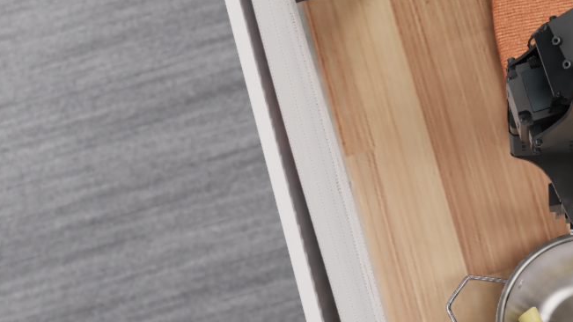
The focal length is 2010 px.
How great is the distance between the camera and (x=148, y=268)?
5.851 ft

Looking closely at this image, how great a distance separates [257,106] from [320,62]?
1.461 ft

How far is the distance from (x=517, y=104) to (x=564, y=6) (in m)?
0.22

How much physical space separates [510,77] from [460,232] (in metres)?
0.18

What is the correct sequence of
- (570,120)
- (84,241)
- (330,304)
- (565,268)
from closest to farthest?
1. (330,304)
2. (570,120)
3. (565,268)
4. (84,241)

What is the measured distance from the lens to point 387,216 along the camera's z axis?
1138 mm

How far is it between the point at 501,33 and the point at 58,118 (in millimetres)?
763

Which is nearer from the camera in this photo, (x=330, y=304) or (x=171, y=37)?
(x=330, y=304)

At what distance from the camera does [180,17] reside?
72.93 inches

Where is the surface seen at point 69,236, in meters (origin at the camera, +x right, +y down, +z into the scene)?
(-0.194, 0.067, 1.804)

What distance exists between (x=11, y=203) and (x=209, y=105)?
200mm

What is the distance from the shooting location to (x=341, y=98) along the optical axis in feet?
3.82

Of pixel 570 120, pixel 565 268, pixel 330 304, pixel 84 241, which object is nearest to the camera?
pixel 330 304

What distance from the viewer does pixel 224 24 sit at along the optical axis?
6.049 ft

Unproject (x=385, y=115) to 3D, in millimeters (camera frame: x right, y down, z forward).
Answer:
(57, -26, 1157)

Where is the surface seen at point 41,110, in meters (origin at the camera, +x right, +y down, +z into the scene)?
(-0.224, -0.046, 1.845)

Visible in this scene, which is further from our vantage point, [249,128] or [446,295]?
[249,128]

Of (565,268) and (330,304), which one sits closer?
(330,304)

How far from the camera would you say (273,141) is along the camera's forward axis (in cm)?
72.5

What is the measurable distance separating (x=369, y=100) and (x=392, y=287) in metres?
0.11

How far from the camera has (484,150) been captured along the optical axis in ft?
3.74

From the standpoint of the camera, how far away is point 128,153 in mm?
1819

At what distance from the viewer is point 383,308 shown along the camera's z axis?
112.2 cm
